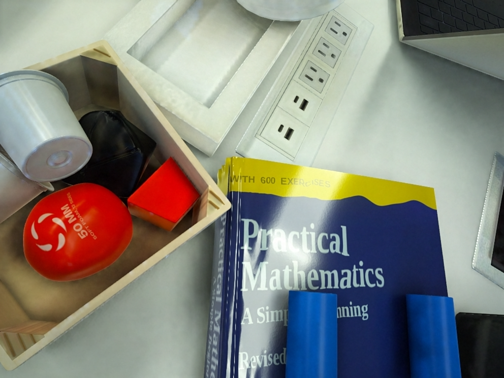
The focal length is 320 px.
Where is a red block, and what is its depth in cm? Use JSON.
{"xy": [158, 197], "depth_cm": 20.4}
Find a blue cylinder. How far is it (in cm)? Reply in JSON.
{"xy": [310, 337], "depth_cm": 17.9}
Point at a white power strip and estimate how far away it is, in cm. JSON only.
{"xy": [296, 114], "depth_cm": 30.8}
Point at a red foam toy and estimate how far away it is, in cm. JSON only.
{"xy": [58, 239], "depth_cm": 17.0}
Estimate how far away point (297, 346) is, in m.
0.181
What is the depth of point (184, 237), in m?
0.183
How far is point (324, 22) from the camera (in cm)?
35.6
